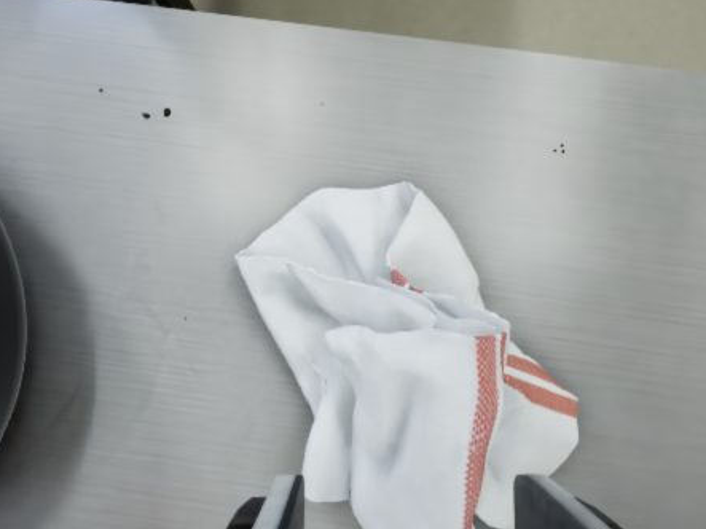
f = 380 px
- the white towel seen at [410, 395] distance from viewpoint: 15.3 cm
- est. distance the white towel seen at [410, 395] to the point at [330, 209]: 10.9 cm
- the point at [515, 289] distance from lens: 22.5 cm
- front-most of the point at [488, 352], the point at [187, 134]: The point at [488, 352]
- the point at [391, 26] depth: 115.8 cm
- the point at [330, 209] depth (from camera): 21.2 cm
